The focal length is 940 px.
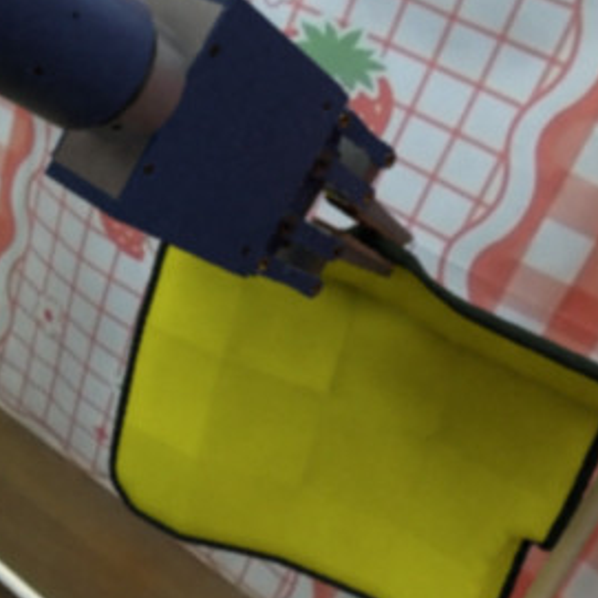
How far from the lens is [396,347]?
53.8cm

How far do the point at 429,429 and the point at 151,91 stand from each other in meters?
0.326

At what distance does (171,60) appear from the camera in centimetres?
28.4

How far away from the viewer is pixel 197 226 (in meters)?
0.324

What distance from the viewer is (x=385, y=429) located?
0.564 m

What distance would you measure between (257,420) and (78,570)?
0.400 metres

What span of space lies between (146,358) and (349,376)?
5.26 inches

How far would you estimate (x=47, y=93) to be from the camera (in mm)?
256

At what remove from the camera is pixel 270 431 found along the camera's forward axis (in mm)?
587

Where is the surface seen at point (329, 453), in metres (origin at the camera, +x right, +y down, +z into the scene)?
(0.019, 0.095, 0.585)

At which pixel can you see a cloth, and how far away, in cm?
(299, 438), 58.6 cm

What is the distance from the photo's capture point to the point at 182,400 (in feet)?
1.948

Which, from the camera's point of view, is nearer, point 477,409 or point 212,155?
point 212,155

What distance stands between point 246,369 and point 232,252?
0.771 feet

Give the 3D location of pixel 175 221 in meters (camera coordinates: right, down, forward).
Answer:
(-0.042, -0.026, 0.315)

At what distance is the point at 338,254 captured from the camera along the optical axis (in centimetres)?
40.8

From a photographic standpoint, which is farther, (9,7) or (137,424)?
(137,424)

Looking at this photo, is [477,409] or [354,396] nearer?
[477,409]
